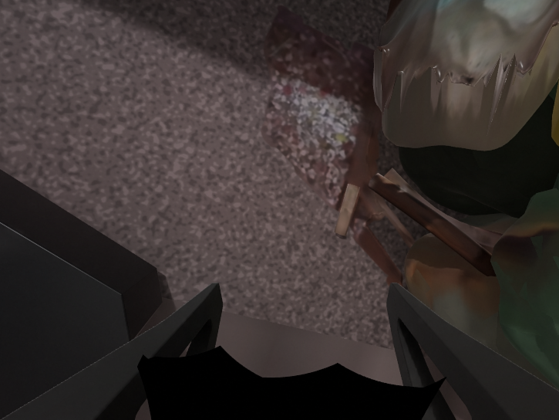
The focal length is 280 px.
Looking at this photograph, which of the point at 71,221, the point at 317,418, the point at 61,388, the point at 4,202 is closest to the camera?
the point at 317,418

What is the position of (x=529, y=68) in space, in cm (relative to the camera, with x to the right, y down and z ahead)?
(30.2, -17.0, 31.0)

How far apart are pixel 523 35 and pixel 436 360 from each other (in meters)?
0.43

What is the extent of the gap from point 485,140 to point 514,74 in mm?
134

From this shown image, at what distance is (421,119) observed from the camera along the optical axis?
1.638 feet

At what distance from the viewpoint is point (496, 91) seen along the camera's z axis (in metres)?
0.35

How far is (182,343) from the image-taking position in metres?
0.09

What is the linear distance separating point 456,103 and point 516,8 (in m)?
0.12

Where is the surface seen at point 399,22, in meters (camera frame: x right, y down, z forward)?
(0.236, -0.363, 0.524)

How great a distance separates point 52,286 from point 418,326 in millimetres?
596

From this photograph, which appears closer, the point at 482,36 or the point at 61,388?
the point at 61,388

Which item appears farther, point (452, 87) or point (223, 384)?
point (452, 87)

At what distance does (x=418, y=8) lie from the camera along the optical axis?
443 mm

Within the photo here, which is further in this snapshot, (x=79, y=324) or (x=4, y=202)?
(x=4, y=202)

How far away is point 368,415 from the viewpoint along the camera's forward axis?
0.048 ft

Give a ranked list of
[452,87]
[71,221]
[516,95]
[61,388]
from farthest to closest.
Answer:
1. [71,221]
2. [452,87]
3. [516,95]
4. [61,388]

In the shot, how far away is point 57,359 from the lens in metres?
0.51

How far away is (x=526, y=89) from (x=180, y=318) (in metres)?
0.47

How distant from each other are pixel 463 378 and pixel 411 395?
7.2 centimetres

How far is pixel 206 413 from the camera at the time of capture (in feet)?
0.05

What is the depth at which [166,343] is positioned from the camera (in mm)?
84

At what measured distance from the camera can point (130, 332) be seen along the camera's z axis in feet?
1.74

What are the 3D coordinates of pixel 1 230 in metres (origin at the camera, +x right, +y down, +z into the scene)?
(-0.435, 0.032, 0.499)
